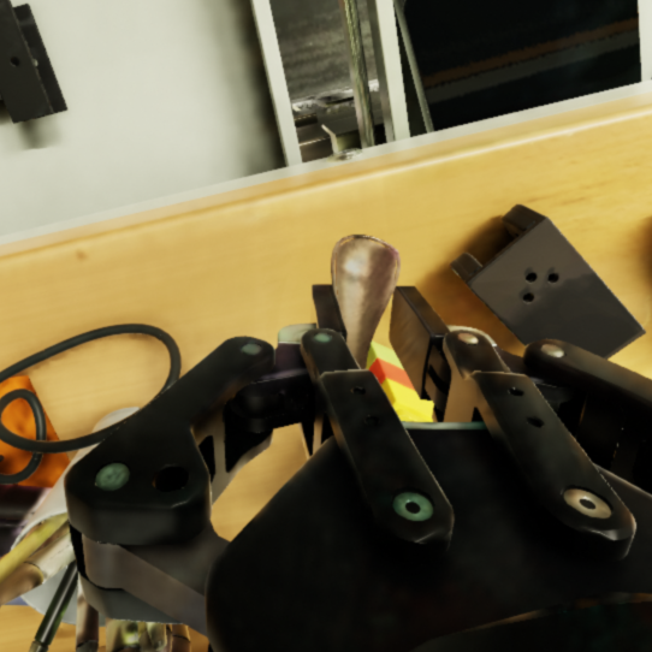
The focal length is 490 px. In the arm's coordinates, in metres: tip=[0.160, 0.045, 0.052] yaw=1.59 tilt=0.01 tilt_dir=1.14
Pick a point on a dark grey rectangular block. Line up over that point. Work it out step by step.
Dark grey rectangular block: at (550, 289)
Where the gripper would land: (325, 232)
Offset right in the image ≈ 0.096 m
Offset up in the image ≈ -0.013 m
Image right, in the arm's axes = (cos(yaw), sin(yaw)) = (cos(1.59), sin(1.59)) = (-0.019, 1.000)
Image up, in the arm's axes = (-sin(yaw), cos(yaw)) = (-1.000, -0.019)
Move = offset right × image right + offset up × image up = 0.096 × (-0.019, 1.000) + (-0.013) × (-1.000, -0.019) = (0.011, 0.096) m
Goal = tip + move = (0.160, 0.045) + (0.011, 0.096) = (0.171, 0.141) m
Distance to move = √(0.011² + 0.096²) = 0.097 m
Lined up before the move (within 0.02 m)? 0.097 ≥ 0.02, so no
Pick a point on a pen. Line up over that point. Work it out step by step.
Pen: at (70, 574)
Where the gripper would land: (325, 232)
Offset right in the image ≈ -0.129 m
Offset up in the image ≈ -0.152 m
Image right, in the arm's axes = (cos(yaw), sin(yaw)) = (cos(1.59), sin(1.59)) = (-0.019, 1.000)
Image up, in the arm's axes = (-sin(yaw), cos(yaw)) = (-1.000, -0.019)
Move = offset right × image right + offset up × image up = -0.129 × (-0.019, 1.000) + (-0.152) × (-1.000, -0.019) = (0.154, -0.126) m
Goal = tip + move = (0.160, 0.045) + (0.154, -0.126) = (0.314, -0.081) m
Distance to move = √(0.154² + (-0.126)²) = 0.199 m
Lined up before the move (within 0.02 m)? 0.199 ≥ 0.02, so no
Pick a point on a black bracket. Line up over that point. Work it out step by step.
Black bracket: at (39, 87)
Where the gripper would land: (325, 232)
Offset right in the image ≈ -0.190 m
Offset up in the image ≈ 0.072 m
Image right, in the arm's axes = (cos(yaw), sin(yaw)) = (cos(1.59), sin(1.59)) = (-0.019, 1.000)
Image up, in the arm's axes = (-sin(yaw), cos(yaw)) = (-1.000, -0.019)
Move = offset right × image right + offset up × image up = -0.190 × (-0.019, 1.000) + 0.072 × (-1.000, -0.019) = (-0.068, -0.191) m
Goal = tip + move = (0.160, 0.045) + (-0.068, -0.191) = (0.092, -0.146) m
Distance to move = √((-0.068)² + (-0.191)²) = 0.203 m
Lined up before the move (within 0.02 m)? 0.203 ≥ 0.02, so no
